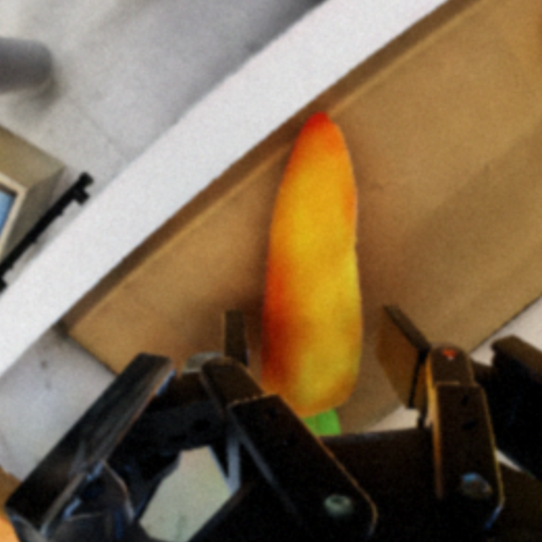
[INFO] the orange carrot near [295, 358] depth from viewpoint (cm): 15.3
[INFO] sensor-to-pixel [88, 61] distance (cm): 54.7
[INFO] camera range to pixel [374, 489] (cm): 8.0
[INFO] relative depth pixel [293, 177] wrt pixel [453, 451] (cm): 6.4
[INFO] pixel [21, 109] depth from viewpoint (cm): 56.1
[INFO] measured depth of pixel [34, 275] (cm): 8.3
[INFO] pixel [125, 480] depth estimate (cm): 9.7
